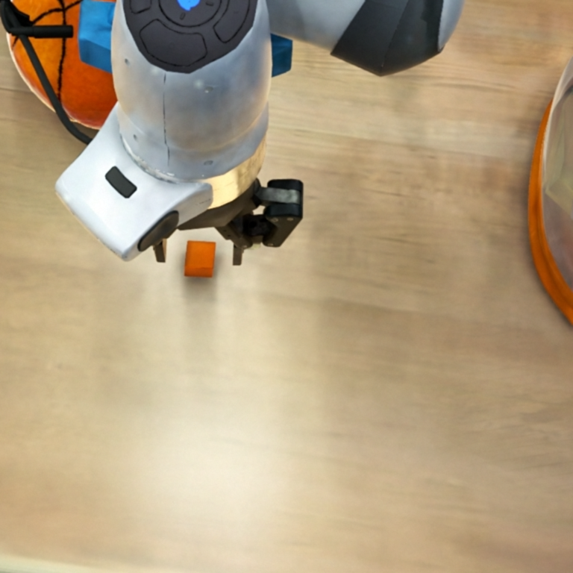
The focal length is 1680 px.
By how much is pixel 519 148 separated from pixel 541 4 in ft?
0.414

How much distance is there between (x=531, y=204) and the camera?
1.230 metres

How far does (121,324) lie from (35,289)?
0.067 m

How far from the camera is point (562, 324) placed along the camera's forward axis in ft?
3.959

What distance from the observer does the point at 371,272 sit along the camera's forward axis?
121.3 centimetres

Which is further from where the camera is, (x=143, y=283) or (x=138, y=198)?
(x=143, y=283)

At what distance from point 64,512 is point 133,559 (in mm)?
57

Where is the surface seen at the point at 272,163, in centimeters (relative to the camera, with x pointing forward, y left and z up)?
(124.0, 1.0, 9.0)

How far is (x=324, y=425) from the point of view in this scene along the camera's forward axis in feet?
3.841

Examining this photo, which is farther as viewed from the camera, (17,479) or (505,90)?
(505,90)

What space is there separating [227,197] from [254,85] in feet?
0.391

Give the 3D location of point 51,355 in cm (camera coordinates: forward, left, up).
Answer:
(117.9, 16.4, -4.8)

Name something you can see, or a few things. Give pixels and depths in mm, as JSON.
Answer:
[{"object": "small orange cube", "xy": [198, 262], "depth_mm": 1187}]

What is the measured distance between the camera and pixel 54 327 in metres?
1.187

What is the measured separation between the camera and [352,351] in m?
1.191

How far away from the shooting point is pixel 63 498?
1.143 metres

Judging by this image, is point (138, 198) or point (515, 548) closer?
point (138, 198)

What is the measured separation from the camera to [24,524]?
1.136 metres
